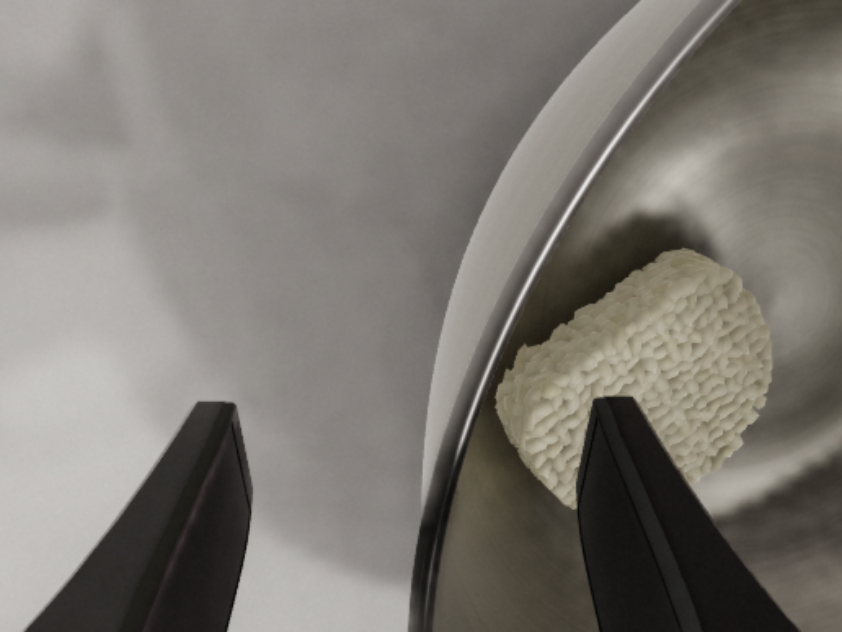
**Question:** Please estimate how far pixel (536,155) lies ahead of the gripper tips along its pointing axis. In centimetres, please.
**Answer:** 1.1 centimetres

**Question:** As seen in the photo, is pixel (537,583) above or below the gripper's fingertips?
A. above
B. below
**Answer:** B. below

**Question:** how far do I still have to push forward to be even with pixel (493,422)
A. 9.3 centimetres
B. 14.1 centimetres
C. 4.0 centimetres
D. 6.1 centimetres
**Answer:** C. 4.0 centimetres

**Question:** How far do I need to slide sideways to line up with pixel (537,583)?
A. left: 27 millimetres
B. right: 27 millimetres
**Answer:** B. right: 27 millimetres

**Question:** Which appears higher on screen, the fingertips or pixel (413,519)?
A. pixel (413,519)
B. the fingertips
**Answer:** B. the fingertips

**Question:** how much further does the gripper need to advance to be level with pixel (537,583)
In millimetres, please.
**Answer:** 20 millimetres

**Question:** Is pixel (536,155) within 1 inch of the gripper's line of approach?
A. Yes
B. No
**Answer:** B. No

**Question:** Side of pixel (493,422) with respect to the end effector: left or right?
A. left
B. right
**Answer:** B. right

